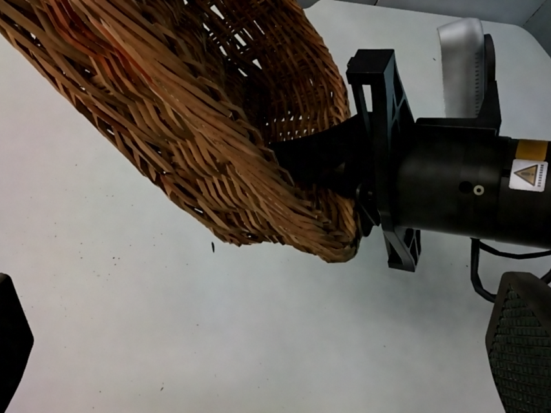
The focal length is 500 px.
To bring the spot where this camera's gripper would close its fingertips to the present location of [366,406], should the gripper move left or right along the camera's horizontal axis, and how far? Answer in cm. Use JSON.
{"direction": "right", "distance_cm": 7.7}

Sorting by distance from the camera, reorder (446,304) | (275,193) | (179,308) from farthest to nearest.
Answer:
1. (446,304)
2. (179,308)
3. (275,193)

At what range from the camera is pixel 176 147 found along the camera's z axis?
0.225 m

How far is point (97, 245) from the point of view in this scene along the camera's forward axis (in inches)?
15.49

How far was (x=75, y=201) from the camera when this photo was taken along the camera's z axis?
1.335 feet

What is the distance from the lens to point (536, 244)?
0.252 meters

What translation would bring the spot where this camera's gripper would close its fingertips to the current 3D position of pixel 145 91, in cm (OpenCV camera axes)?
(-4.6, -6.6, 9.0)

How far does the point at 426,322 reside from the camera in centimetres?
47.1

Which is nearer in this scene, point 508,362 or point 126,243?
point 508,362

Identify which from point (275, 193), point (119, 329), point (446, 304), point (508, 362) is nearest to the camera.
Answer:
point (508, 362)

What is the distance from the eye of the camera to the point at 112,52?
19.0 cm

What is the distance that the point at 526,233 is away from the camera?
24.7 cm

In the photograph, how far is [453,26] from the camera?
289 millimetres

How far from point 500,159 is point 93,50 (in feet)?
0.631

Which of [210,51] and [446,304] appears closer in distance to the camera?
[210,51]

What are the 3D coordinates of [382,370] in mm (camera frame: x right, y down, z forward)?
(91, 140, 425)

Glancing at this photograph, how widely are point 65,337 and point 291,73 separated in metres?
0.243

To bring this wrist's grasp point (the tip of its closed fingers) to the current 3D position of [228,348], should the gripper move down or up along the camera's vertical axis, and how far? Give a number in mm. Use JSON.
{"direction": "down", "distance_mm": 88}

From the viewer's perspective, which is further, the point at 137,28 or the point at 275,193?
the point at 275,193

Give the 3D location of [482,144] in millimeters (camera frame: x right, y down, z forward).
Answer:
(107, -32, 257)

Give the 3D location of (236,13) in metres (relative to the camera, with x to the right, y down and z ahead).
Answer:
(-0.026, -0.132, 0.343)

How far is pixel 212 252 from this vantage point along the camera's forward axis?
1.402 feet

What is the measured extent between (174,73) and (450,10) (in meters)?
0.860

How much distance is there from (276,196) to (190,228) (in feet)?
0.763

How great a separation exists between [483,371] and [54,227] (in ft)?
1.301

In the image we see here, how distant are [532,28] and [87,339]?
1.070 metres

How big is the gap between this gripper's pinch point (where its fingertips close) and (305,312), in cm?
33.0
